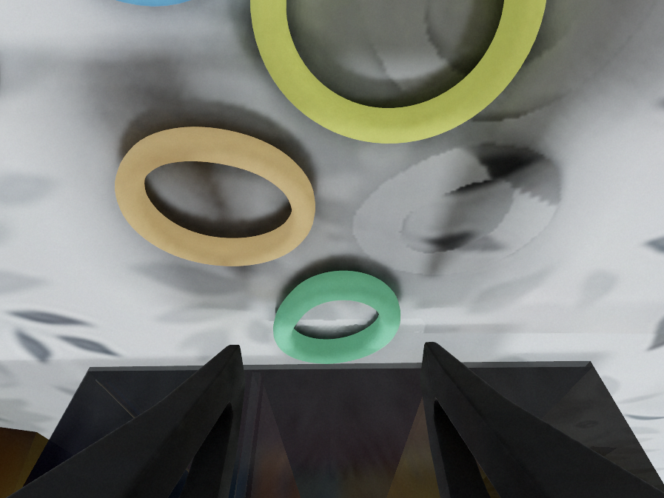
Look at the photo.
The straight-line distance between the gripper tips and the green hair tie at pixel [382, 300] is 2.1cm.
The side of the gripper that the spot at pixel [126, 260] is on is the left.
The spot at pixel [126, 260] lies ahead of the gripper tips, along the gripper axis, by 1.2cm.
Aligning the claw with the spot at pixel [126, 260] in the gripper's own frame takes 5.5cm left and 2.4cm up.
